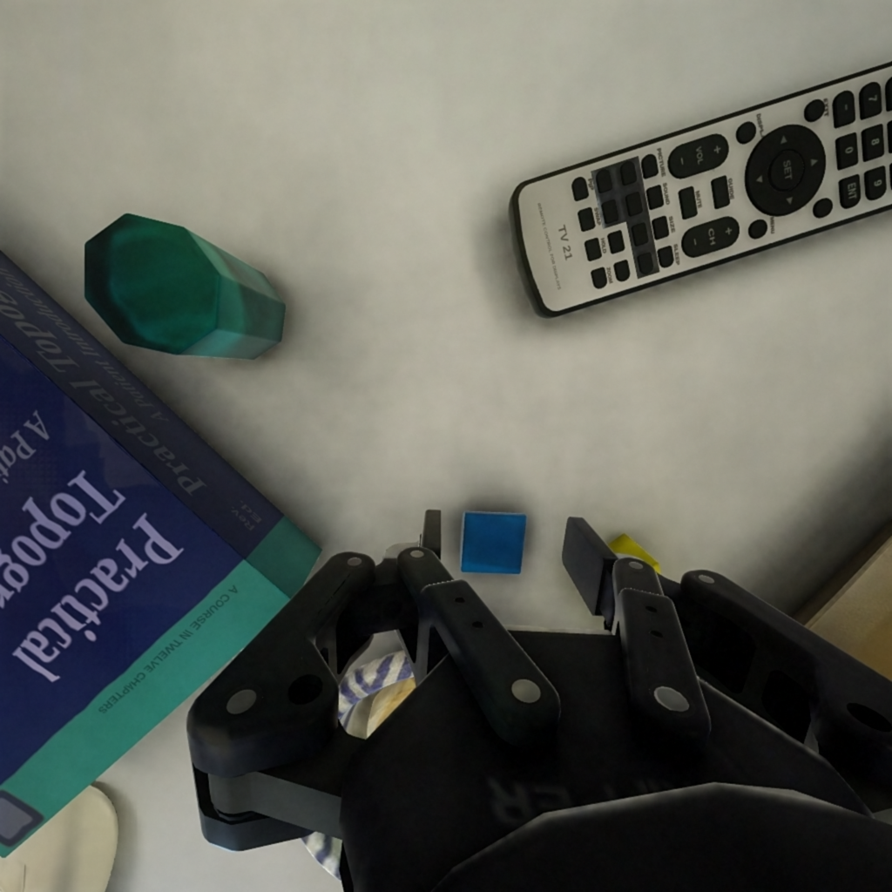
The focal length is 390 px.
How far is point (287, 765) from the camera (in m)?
0.065
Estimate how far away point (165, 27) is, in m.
0.145
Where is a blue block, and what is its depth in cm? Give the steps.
Pixel: (485, 542)
Edge pixels: (460, 541), (523, 544)
Size in pixels = √((523 − 460)² + (544 − 541)²) = 63 px
True size ≈ 2.9 cm
Distance from the camera = focal length × true size ÷ size in pixels = 390 × 2.9 ÷ 63 = 18.0 cm
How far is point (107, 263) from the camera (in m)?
0.111
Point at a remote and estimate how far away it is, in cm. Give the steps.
Pixel: (707, 199)
Edge pixels: (691, 126), (734, 260)
Size in pixels = √((734 − 691)² + (260 − 126)²) = 141 px
True size ≈ 5.0 cm
Distance from the camera = focal length × true size ÷ size in pixels = 390 × 5.0 ÷ 141 = 13.8 cm
